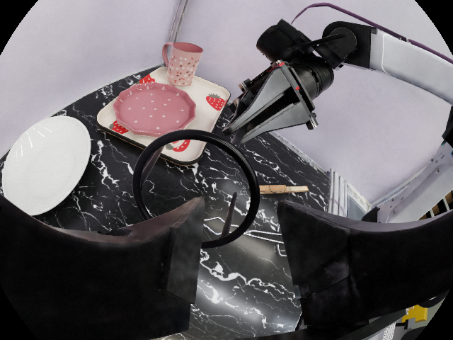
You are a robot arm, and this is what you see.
Is the pink round plate located at (156, 103) within a radius of 16 centimeters around the gripper fingertips? Yes or no?
no
How far are you from the white round plate located at (52, 161)? Measure from the fingertips. Answer in a sentence.
It measures 35.8 centimeters.
Sideways adjustment for the pink mug? Tell me briefly.
Just about 13.3 centimeters left.
